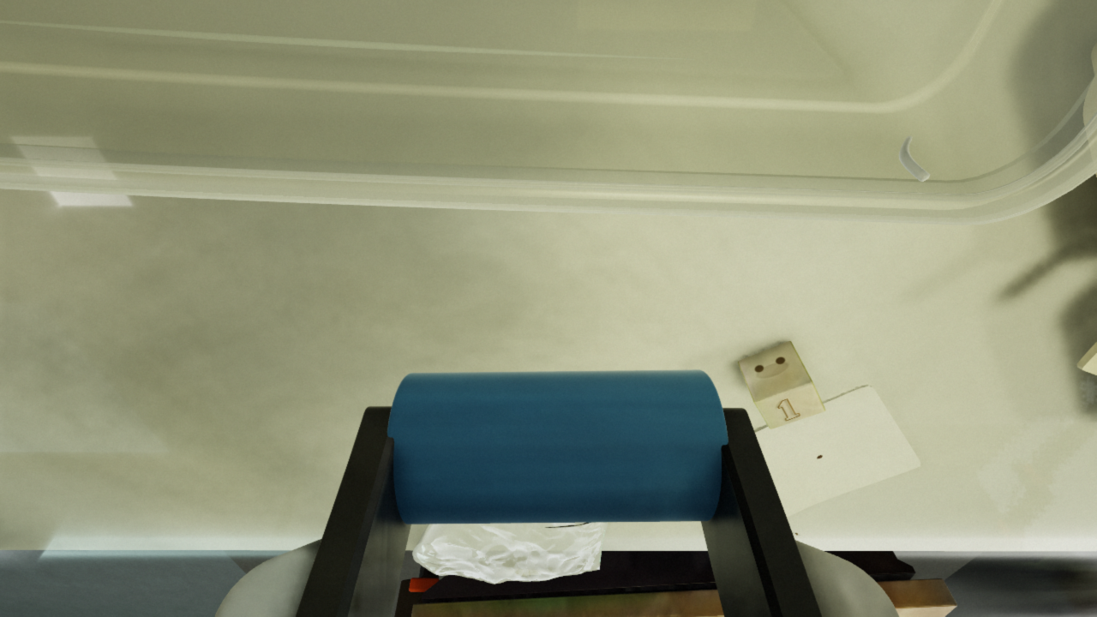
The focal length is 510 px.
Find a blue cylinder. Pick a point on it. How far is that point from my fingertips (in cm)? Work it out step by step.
Where the fingertips would meet: pixel (556, 418), depth ~ 10.3 cm
Blue cylinder: pixel (467, 469), depth ~ 8.6 cm
Ahead = object depth - fingertip depth = 8.6 - 10.3 = -1.7 cm
Right of the fingertips ~ -1.5 cm
Down from the fingertips ~ 0.5 cm
Distance = sqrt(ahead**2 + right**2 + down**2) = sqrt((-1.7)**2 + (-1.5)**2 + 0.5**2) = 2.3 cm
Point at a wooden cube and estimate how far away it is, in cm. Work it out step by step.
Pixel: (774, 380)
Edges: (766, 349), (795, 421)
Apparent size = sqrt((795 - 766)**2 + (421 - 349)**2) = 78 px
True size ~ 4.1 cm
Depth = focal length * true size / apparent size = 510 * 4.1 / 78 = 26.8 cm
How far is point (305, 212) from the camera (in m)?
0.22
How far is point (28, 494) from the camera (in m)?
0.39
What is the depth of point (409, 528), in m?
0.10
